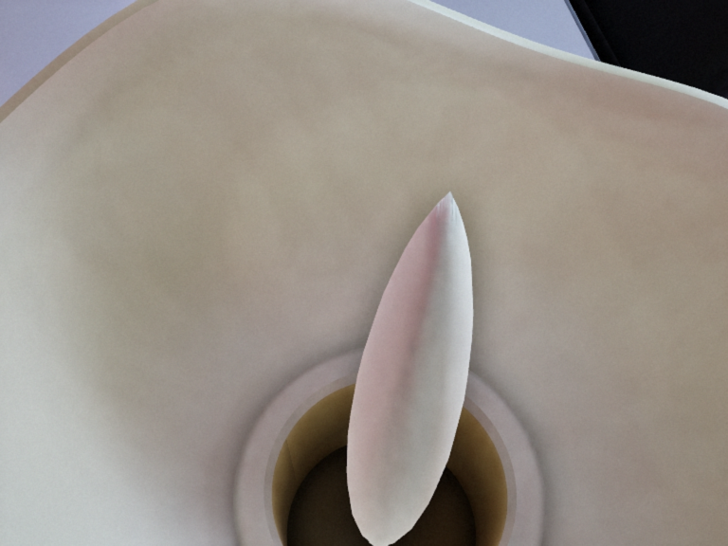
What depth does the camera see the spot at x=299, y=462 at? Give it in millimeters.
58
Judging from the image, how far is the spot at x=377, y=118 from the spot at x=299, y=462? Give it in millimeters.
25
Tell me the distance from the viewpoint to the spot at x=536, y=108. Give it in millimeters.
50
